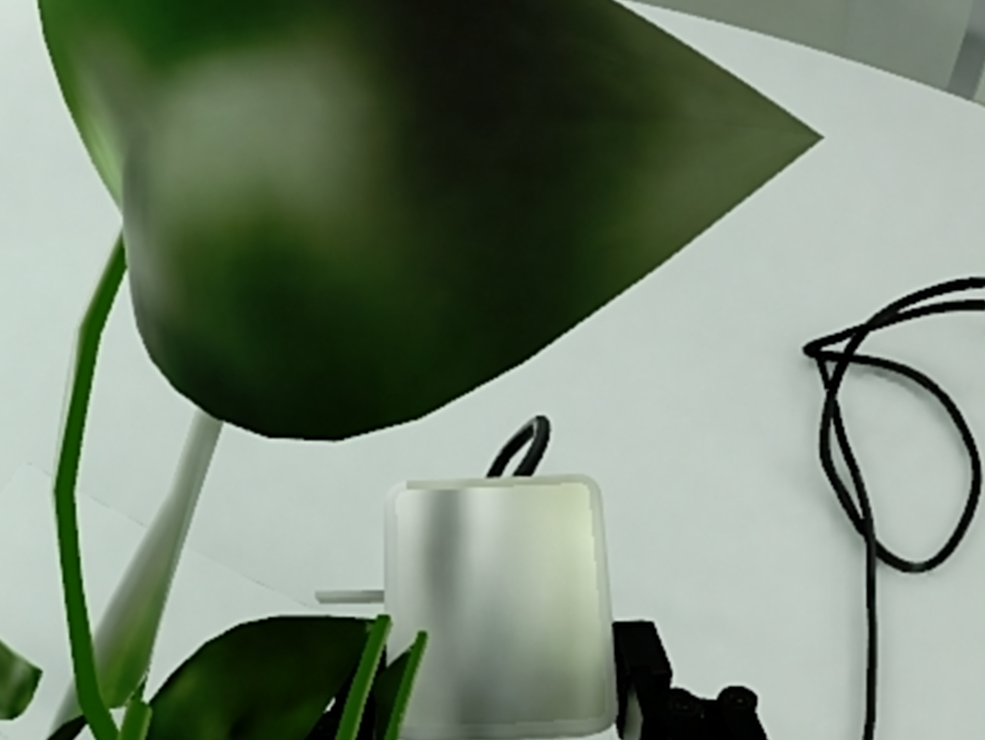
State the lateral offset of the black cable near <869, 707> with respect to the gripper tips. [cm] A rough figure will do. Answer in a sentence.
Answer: The sideways correction needed to align the end effector with the black cable near <869, 707> is 15 centimetres to the right.
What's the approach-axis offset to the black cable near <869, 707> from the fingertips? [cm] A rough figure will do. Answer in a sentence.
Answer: For the fingertips to be even with the black cable near <869, 707>, the arm must advance 8 centimetres.
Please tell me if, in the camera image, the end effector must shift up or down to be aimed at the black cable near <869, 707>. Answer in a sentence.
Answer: To point straight at the black cable near <869, 707>, the robot's hand shifts in its camera picture down.
